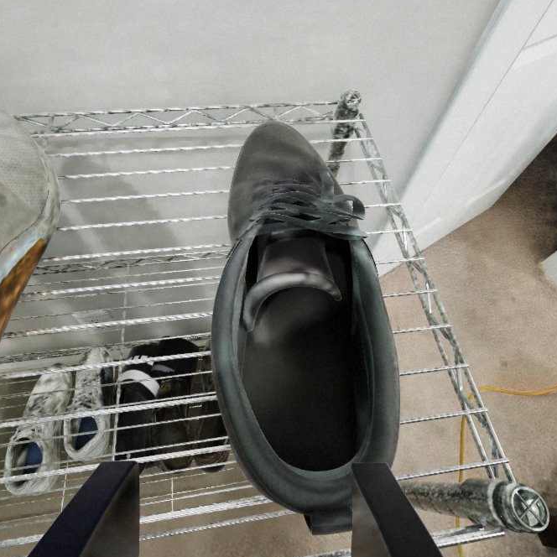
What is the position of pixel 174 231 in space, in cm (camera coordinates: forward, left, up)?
(62.7, 19.3, 9.0)

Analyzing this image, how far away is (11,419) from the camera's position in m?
0.46

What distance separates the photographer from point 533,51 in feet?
2.09

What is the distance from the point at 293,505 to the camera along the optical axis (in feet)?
0.43

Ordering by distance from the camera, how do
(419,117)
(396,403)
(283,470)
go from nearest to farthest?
(283,470)
(396,403)
(419,117)

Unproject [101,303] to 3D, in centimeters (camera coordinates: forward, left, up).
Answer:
(79.9, 41.8, -5.4)

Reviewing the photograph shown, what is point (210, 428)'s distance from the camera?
85.4cm

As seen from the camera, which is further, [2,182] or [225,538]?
[225,538]

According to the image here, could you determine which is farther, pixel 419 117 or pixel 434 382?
pixel 434 382

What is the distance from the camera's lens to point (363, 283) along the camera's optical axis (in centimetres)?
18.1

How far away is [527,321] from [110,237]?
4.535 feet

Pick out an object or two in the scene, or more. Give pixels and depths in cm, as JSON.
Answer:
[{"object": "dark sneaker", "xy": [300, 249], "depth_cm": 20.2}, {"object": "metal wire shoe rack", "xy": [463, 499], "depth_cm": 23.9}]

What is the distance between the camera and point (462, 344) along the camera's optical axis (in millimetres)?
1217

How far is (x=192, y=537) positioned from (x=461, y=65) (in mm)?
1122

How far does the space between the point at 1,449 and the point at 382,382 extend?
1190 mm

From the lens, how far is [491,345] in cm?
122.5

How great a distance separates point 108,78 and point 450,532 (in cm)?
50.7

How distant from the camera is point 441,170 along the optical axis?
616mm
